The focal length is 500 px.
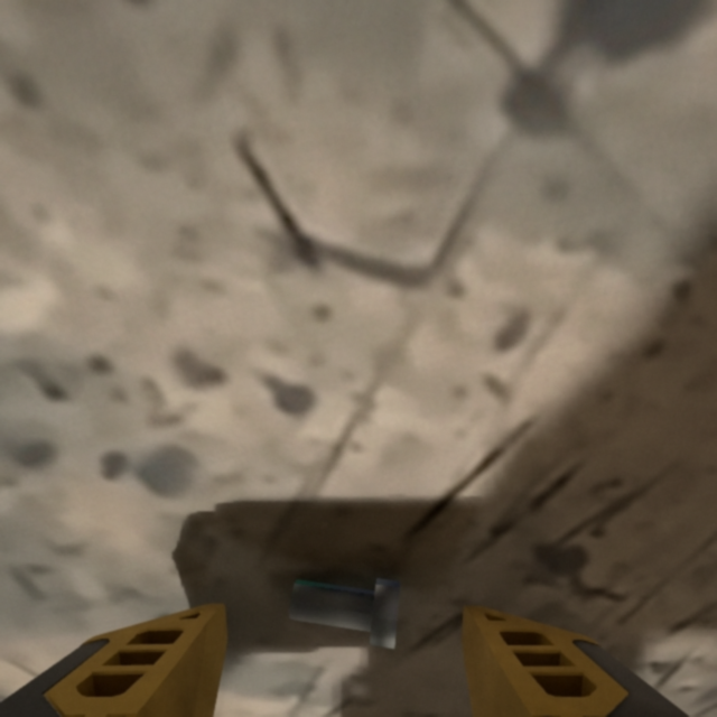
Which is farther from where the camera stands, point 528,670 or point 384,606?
point 384,606

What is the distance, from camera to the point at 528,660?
0.111 m

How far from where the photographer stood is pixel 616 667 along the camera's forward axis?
0.337 feet

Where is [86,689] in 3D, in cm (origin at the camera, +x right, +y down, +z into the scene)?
(-5.3, 6.5, 9.8)

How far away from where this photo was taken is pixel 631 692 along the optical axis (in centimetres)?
9.2

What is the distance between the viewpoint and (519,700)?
0.091 metres

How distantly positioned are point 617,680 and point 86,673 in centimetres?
10.4

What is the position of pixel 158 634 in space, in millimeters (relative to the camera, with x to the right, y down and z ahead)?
(-49, 68, 124)

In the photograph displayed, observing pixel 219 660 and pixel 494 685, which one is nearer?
pixel 494 685

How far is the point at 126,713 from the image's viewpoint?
0.279 ft

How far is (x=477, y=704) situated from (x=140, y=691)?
8.1 cm

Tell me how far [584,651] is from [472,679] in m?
0.036

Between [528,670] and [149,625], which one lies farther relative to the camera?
[149,625]

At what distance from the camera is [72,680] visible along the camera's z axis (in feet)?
0.319

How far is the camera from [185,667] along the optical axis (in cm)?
10.9

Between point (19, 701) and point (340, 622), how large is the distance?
7.9cm

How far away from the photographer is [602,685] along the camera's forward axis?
9.5cm

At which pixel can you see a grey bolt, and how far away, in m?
(306,607), 0.145 m
